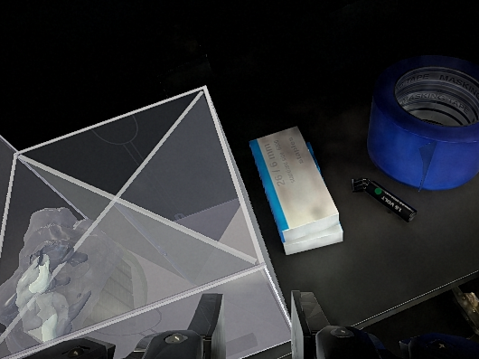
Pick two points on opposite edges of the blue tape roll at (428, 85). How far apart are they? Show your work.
Physical size ≈ 13.0 cm
Opposite edges: (392, 179), (468, 61)
Size in pixels = √((468 - 392)² + (179 - 61)²) = 140 px
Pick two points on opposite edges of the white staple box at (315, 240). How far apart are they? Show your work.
Physical size ≈ 5.5 cm
Opposite edges: (285, 252), (342, 230)
Size in pixels = √((342 - 285)² + (252 - 230)²) = 61 px
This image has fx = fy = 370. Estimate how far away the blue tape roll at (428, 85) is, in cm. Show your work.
Depth = focal length × physical size / size in pixels = 370 × 13.0 / 140 = 34.4 cm
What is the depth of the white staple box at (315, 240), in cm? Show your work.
Depth = focal length × physical size / size in pixels = 370 × 5.5 / 61 = 33.4 cm
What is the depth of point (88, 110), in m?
0.540
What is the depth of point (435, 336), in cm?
7.9
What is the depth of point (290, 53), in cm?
52.5
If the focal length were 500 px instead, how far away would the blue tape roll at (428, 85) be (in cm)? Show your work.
Depth = focal length × physical size / size in pixels = 500 × 13.0 / 140 = 46.4 cm
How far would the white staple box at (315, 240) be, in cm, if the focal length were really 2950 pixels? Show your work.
Depth = focal length × physical size / size in pixels = 2950 × 5.5 / 61 = 266.0 cm
